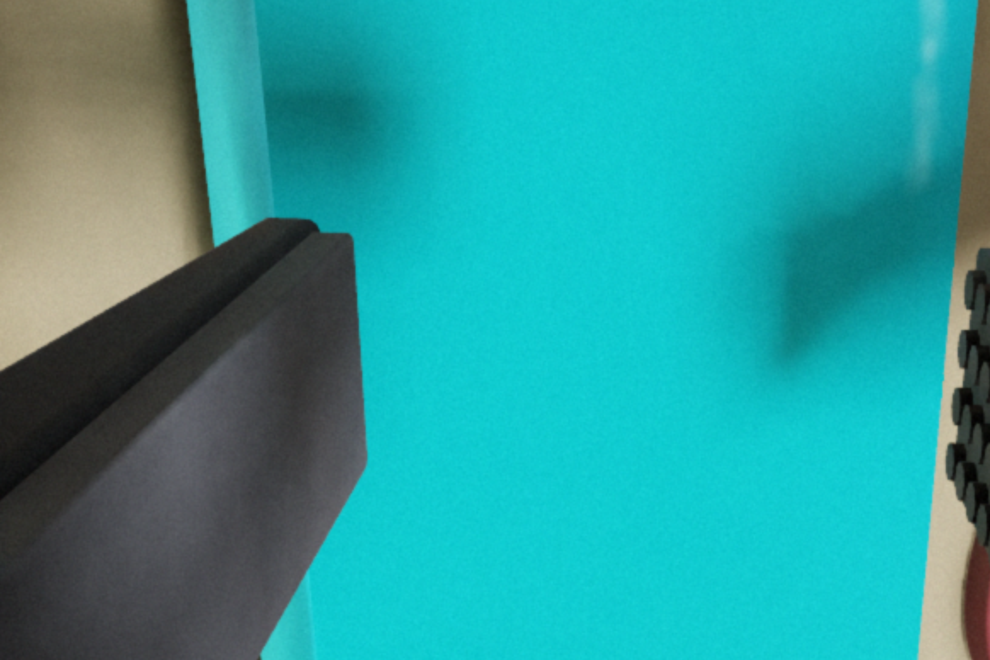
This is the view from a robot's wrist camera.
Determine the lateral and vertical displacement of the end effector required to align it with the spot at (473, 616) in the gripper's frame.
(A) 1 inch left; 2 inches up (B) 1 inch right; 2 inches up (C) 1 inch left; 2 inches down (D) 1 inch right; 2 inches down
Answer:
(C)
Along the gripper's pointing direction, how far is the fingertip plane from the spot at (953, 169)?
(A) 5 inches (B) 7 inches (C) 10 inches
Answer:
(A)
What left-right shift would put the TCP in line with the spot at (953, 169)?
(A) 2 inches right (B) 2 inches left
Answer:
(A)
left or right of the gripper, the spot at (553, 72)?
(A) right (B) left
Answer:
(B)
What's the depth of the spot at (553, 72) in this frame?
(A) 14 inches (B) 32 inches (C) 3 inches (D) 7 inches
Answer:
(D)
